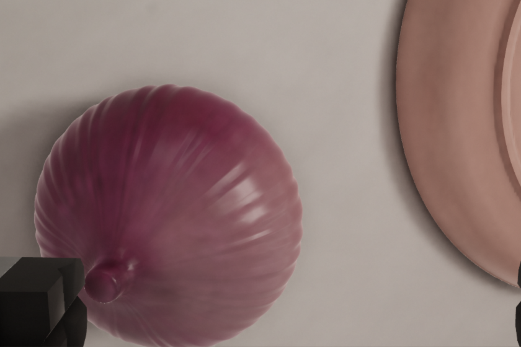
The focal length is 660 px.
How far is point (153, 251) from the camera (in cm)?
15.9
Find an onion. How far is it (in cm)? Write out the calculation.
Pixel: (198, 173)
Edge pixels: (91, 106), (251, 325)
Apparent span = √((251 − 91)² + (325 − 106)²) = 271 px
Actual span ≈ 7.2 cm
Distance from the camera = focal length × actual span ÷ apparent span = 660 × 7.2 ÷ 271 = 17.5 cm
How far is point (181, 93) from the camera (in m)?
0.175
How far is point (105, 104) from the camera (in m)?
0.178
